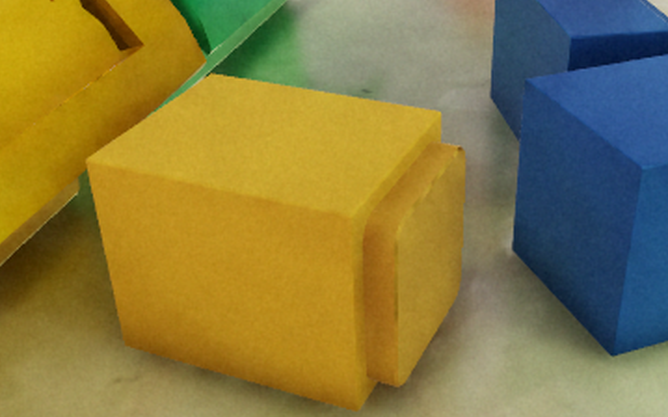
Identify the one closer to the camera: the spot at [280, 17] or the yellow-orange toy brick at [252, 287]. the yellow-orange toy brick at [252, 287]
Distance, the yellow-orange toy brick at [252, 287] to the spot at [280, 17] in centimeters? 15.7 centimeters
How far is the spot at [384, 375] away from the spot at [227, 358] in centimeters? 2.3 centimeters
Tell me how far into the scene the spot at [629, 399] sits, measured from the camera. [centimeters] 12.7 centimeters
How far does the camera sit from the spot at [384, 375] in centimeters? 12.5 centimeters
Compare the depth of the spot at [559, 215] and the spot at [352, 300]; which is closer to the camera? the spot at [352, 300]
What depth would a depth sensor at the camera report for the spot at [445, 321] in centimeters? 14.4 centimeters
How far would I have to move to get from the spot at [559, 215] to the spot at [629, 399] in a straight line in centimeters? 3.0 centimeters
